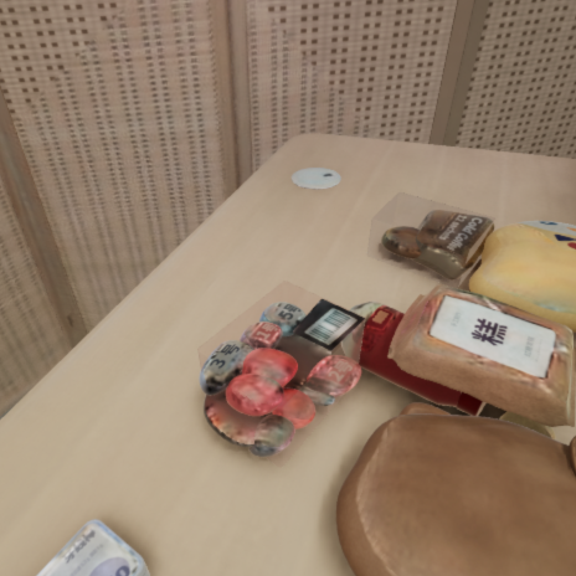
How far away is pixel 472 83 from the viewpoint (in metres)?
1.094

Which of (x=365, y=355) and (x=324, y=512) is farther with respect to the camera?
(x=365, y=355)

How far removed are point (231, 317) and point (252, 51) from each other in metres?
0.676

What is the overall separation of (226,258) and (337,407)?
24.8 cm

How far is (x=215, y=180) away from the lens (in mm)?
1085

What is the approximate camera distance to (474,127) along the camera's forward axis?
1.160 metres

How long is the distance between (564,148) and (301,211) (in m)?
0.969

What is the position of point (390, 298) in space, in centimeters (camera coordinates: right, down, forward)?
(10.4, 1.2, 49.8)

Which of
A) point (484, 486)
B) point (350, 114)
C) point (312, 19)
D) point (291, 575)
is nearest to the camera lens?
point (484, 486)

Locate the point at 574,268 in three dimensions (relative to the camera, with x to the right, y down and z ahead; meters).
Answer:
(0.246, -0.015, 0.431)

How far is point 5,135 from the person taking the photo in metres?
0.989

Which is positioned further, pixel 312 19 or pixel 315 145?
pixel 312 19

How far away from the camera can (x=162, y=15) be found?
35.21 inches

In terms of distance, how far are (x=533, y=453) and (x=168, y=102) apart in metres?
0.939

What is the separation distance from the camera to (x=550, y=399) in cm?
28.8

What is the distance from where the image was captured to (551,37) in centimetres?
110.1

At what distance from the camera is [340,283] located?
51.9 cm
